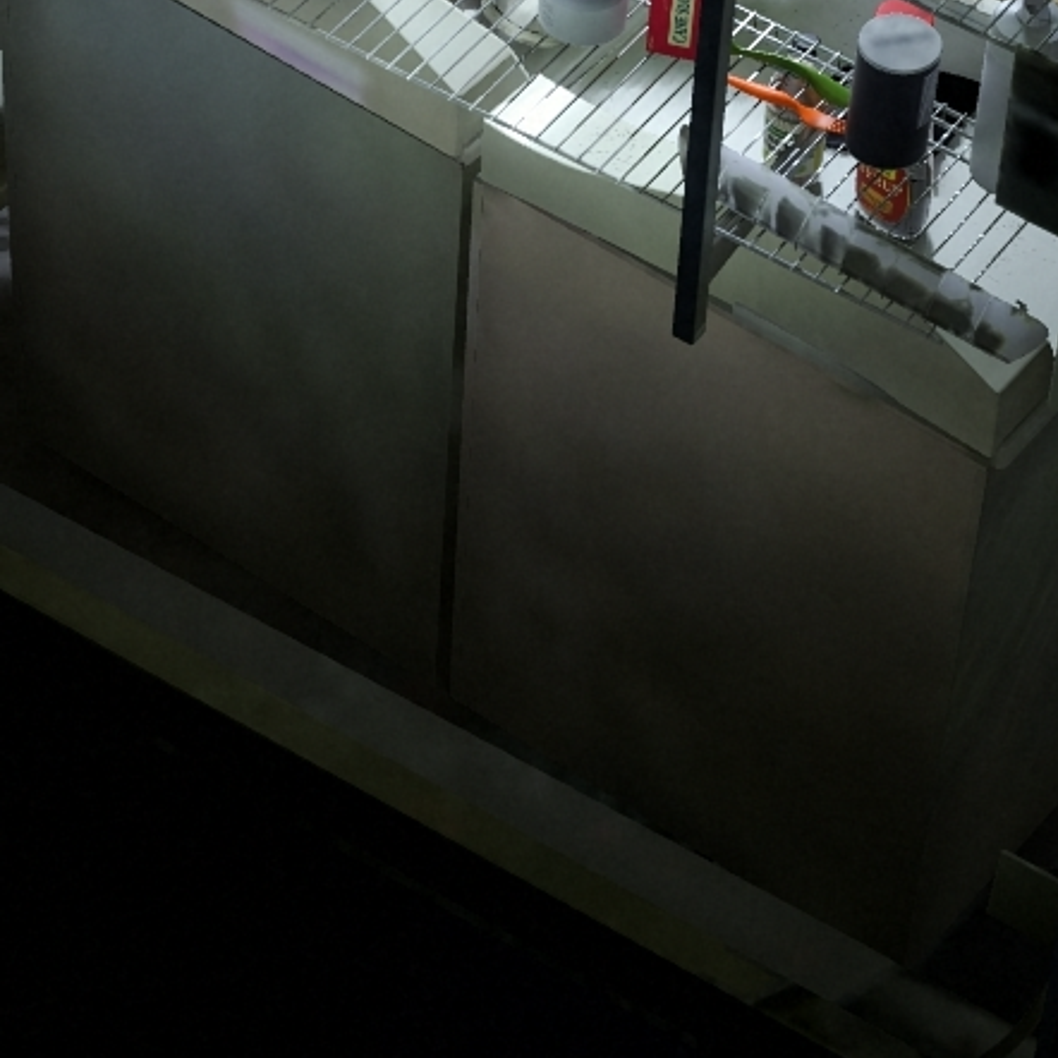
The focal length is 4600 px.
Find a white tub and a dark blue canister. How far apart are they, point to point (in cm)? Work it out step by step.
White tub: at (561, 20), depth ≈ 464.4 cm
Dark blue canister: at (879, 113), depth ≈ 452.3 cm
Difference in the image plane ≈ 33.5 cm
Depth difference = 464.4 - 452.3 = 12.1 cm
Total distance = √(difference in the image plane² + depth difference²) = √(33.5² + 12.1²) = 35.6 cm
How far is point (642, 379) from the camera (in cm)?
503.2
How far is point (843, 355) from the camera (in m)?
4.817
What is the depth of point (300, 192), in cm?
521.8
